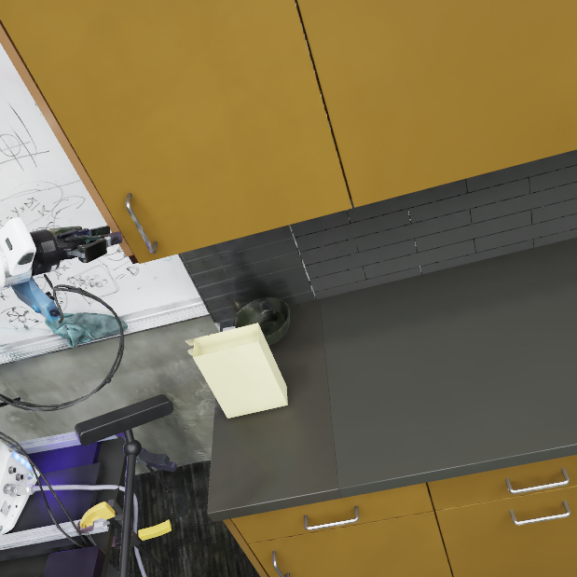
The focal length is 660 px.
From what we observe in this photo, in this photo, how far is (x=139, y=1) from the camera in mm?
1030

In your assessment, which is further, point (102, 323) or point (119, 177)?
point (102, 323)

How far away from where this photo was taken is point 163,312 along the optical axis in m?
2.092

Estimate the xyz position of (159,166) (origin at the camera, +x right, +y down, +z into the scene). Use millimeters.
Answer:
(-238, -226, 1221)

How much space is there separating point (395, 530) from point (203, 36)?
1.188m

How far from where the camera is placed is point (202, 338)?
155.9 cm

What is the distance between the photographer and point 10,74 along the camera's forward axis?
1581 millimetres

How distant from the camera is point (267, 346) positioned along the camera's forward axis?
156.7cm

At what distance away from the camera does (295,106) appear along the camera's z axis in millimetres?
1153

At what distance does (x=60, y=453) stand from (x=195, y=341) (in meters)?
0.446

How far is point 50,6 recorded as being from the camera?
3.378ft

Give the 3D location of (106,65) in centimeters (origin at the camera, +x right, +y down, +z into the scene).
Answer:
(-30.2, -37.0, 109.4)

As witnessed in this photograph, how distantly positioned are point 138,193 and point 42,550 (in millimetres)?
804

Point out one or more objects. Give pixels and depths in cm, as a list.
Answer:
- open carton (234, 364): 153.1 cm

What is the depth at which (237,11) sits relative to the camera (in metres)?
1.045

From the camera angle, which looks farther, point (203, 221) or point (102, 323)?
point (102, 323)

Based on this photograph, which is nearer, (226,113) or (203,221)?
(226,113)

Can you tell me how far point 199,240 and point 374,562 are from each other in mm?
962
